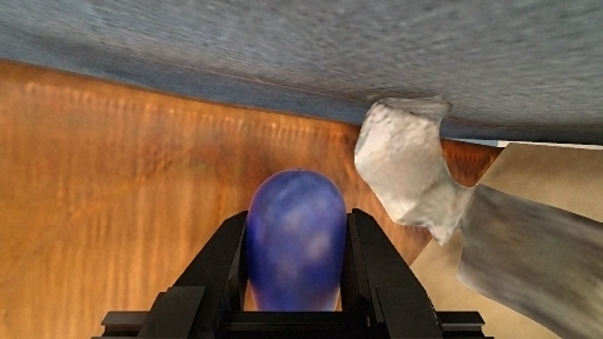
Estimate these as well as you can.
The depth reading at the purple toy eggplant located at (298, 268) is 85 millimetres.
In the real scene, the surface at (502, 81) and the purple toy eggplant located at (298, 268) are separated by 89 millimetres, point to point.
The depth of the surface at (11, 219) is 96 millimetres.
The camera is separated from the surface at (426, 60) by 75 millimetres.
